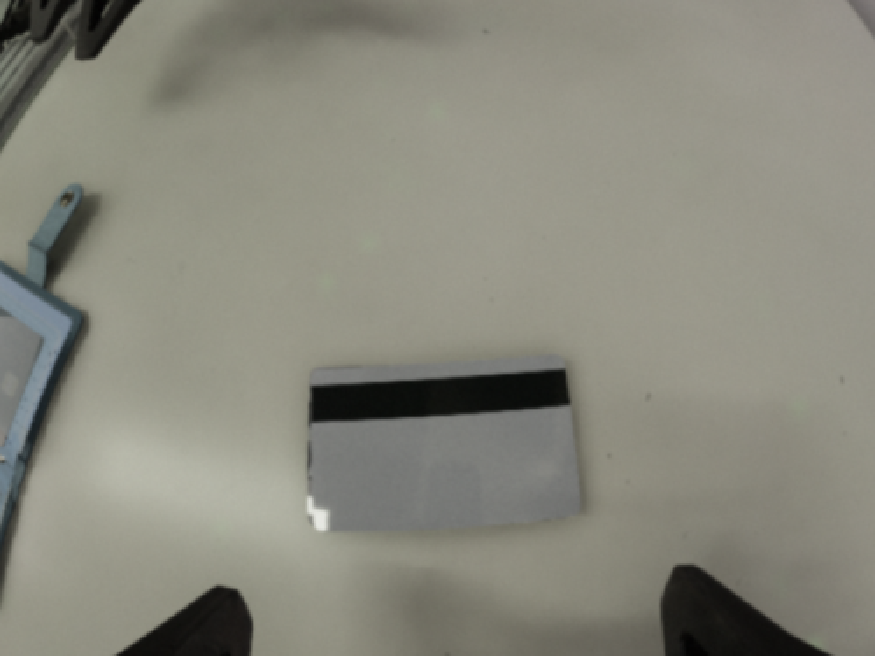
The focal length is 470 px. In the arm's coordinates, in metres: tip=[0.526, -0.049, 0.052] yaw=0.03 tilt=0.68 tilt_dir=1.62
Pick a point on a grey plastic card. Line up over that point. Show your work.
Grey plastic card: pixel (472, 442)
Going straight down, the gripper lands at: (448, 577)
Offset right in the picture ≈ 0.008 m
Offset up in the picture ≈ 0.044 m
Picture right, in the arm's axes = (cos(yaw), sin(yaw)) = (cos(0.03), sin(0.03)) = (1.000, 0.030)
Picture up, in the arm's axes = (-sin(yaw), cos(yaw)) = (-0.030, 1.000)
Move = offset right × picture right + offset up × picture up = 0.008 × (1.000, 0.030) + 0.044 × (-0.030, 1.000) = (0.007, 0.044) m
Target = tip + move = (0.526, -0.049) + (0.007, 0.044) = (0.533, -0.005) m
Length of the move = √(0.007² + 0.044²) = 0.045 m
Lined up to begin with (within 0.02 m)? 0.045 ≥ 0.02, so no
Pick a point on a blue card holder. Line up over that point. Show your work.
Blue card holder: pixel (21, 318)
Going straight down, the gripper lands at: (448, 577)
Offset right in the picture ≈ -0.192 m
Offset up in the picture ≈ 0.089 m
Picture right, in the arm's axes = (cos(yaw), sin(yaw)) = (cos(0.03), sin(0.03)) = (1.000, 0.030)
Picture up, in the arm's axes = (-sin(yaw), cos(yaw)) = (-0.030, 1.000)
Move = offset right × picture right + offset up × picture up = -0.192 × (1.000, 0.030) + 0.089 × (-0.030, 1.000) = (-0.195, 0.083) m
Target = tip + move = (0.526, -0.049) + (-0.195, 0.083) = (0.331, 0.034) m
Length of the move = √((-0.195)² + 0.083²) = 0.212 m
Lined up to begin with (within 0.02 m)? 0.212 ≥ 0.02, so no
